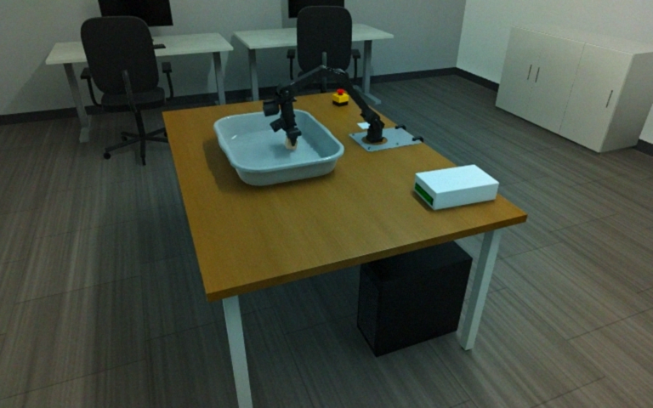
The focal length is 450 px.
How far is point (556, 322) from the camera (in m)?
2.151
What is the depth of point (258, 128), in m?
2.215
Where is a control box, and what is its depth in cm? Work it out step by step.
Pixel: (457, 179)
Edges: (416, 192), (495, 181)
Size in pixels = √((495 - 416)² + (192 - 181)²) = 80 px
Actual size ≈ 29.1 cm
Depth = focal length · actual size / size in pixels = 450 · 29.1 / 80 = 163.7 cm
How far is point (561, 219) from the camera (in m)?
2.936
